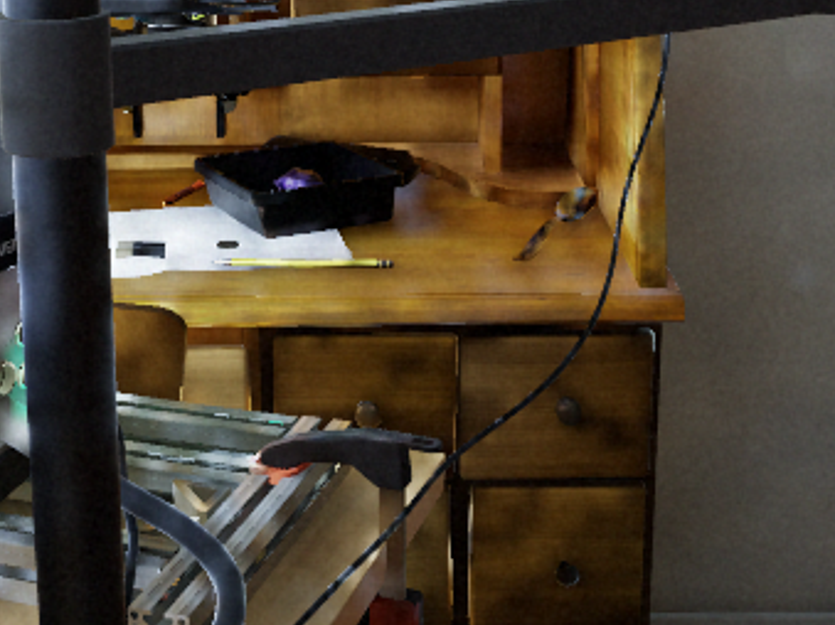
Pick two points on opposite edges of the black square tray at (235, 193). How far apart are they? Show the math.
True size ≈ 21.0 cm
Opposite edges: (211, 200), (403, 176)
Size in the image = √((403 − 211)² + (200 − 176)²) = 193 px
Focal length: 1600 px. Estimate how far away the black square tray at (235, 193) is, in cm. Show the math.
Depth = focal length × true size ÷ size in the image = 1600 × 21.0 ÷ 193 = 174.1 cm
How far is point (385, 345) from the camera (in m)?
1.469
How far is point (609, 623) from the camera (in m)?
1.540
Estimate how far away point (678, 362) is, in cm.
211.0
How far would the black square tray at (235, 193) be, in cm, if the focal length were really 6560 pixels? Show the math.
Depth = focal length × true size ÷ size in the image = 6560 × 21.0 ÷ 193 = 713.8 cm
